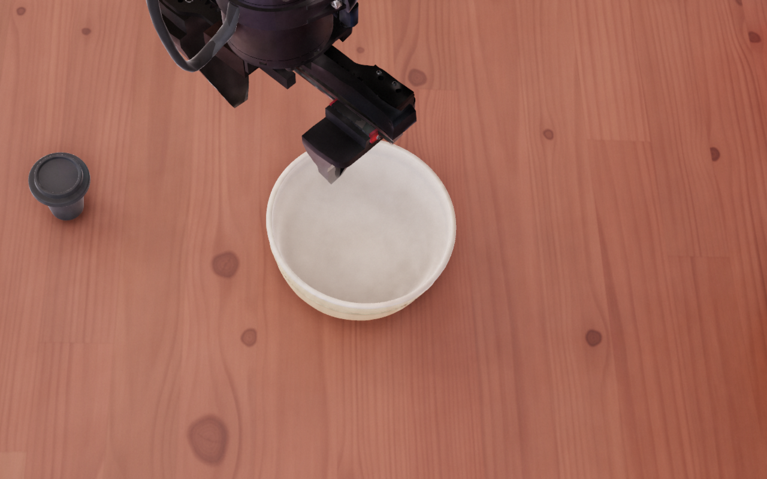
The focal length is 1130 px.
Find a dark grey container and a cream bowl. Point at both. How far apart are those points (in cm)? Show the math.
Dark grey container: pixel (69, 177), depth ≈ 69.7 cm
Cream bowl: pixel (386, 195), depth ≈ 74.2 cm
Gap in the image plane ≈ 19.6 cm
Depth gap = 74.2 - 69.7 = 4.5 cm
Straight-line distance = √(gap in the image plane² + depth gap²) = √(19.6² + 4.5²) = 20.1 cm
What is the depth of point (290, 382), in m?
0.700
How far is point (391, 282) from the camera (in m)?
0.729
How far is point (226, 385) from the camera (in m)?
0.695
